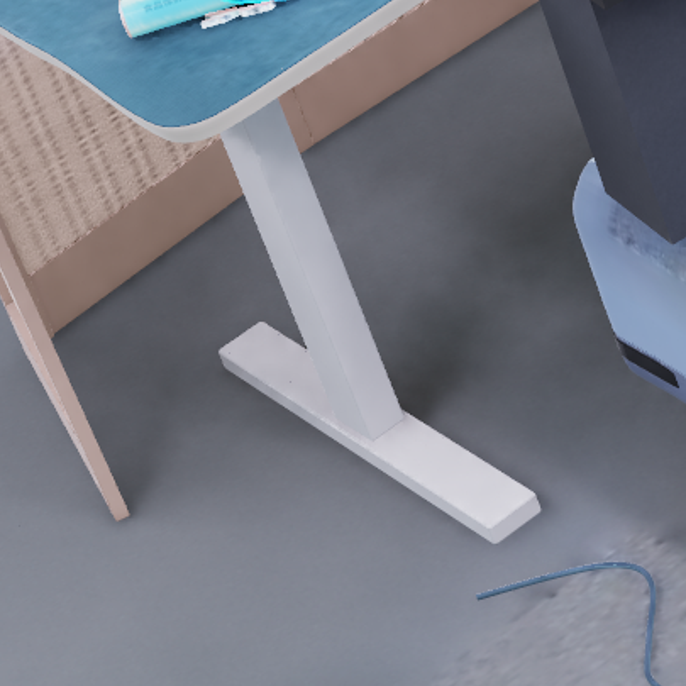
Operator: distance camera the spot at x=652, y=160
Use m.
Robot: I'd estimate 4.07 m.
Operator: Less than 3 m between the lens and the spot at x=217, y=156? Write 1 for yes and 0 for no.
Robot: 0
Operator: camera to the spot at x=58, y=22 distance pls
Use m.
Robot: Approximately 4.19 m.
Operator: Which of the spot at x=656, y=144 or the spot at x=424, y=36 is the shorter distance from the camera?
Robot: It's the spot at x=656, y=144.
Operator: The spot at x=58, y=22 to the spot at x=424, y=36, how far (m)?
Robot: That's roughly 1.16 m.
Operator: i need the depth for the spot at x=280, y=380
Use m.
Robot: The spot at x=280, y=380 sits about 4.81 m away.
